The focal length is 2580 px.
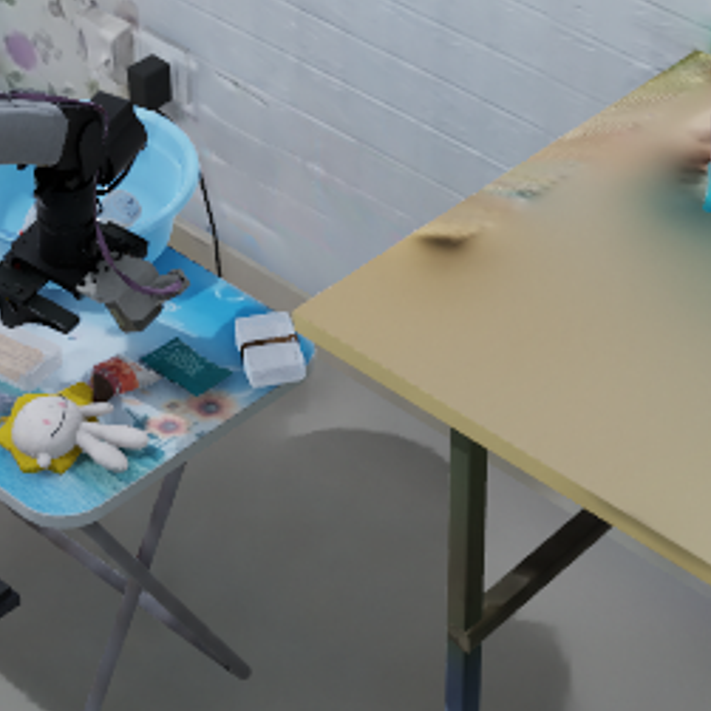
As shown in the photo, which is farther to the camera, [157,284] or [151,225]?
[151,225]

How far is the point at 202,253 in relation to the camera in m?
3.515

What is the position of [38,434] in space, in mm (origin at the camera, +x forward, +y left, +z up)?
(2467, 301, -75)

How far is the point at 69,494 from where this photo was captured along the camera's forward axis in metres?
2.459

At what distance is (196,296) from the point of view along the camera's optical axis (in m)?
2.688

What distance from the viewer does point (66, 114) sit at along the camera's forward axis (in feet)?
7.567

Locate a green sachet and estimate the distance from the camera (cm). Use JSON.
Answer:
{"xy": [168, 361], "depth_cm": 258.5}

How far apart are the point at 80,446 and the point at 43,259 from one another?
0.183 metres

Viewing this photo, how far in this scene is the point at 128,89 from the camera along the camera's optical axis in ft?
11.026

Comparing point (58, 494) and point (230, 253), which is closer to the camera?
point (58, 494)

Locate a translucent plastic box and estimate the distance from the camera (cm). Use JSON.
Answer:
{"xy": [276, 366], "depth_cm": 256.0}

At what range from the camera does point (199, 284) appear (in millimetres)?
2703

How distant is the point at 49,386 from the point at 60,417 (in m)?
0.108

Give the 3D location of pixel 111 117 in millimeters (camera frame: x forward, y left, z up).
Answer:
(2415, 228, 223)

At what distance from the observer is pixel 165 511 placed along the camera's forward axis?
2730 mm

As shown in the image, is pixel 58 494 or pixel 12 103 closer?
pixel 12 103

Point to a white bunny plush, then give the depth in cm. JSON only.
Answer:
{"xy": [55, 448], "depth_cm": 247.1}

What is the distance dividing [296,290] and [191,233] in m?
0.198

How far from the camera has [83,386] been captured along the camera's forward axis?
8.401ft

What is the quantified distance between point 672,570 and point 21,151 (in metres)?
1.162
